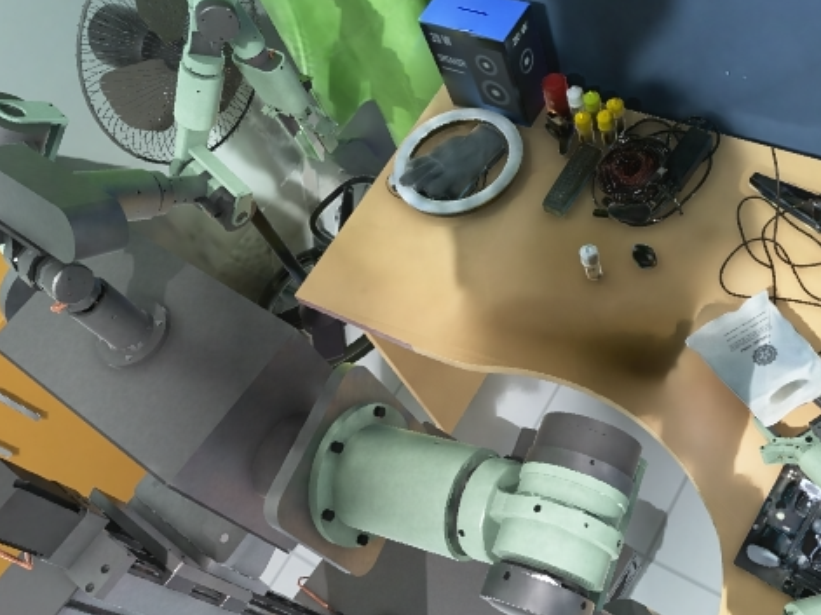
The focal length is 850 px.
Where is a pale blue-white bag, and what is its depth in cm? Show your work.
Location: (781, 380)
Edge pixels: (728, 388), (797, 331)
Size in the image = √((797 − 728)² + (388 − 331)²) = 89 px
Real size ≈ 13.5 cm
Depth = focal length × real size / size in the image = 850 × 13.5 / 89 = 128.9 cm
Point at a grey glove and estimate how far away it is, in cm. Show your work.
Location: (469, 154)
Edge pixels: (420, 194), (488, 125)
Size in the image = √((488 − 420)² + (194 − 125)²) = 97 px
Real size ≈ 19.1 cm
Depth = focal length × real size / size in the image = 850 × 19.1 / 97 = 167.4 cm
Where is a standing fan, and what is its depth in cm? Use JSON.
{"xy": [150, 70], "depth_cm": 155.5}
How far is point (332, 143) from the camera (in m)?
1.43
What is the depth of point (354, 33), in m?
1.93
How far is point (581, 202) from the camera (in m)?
1.52
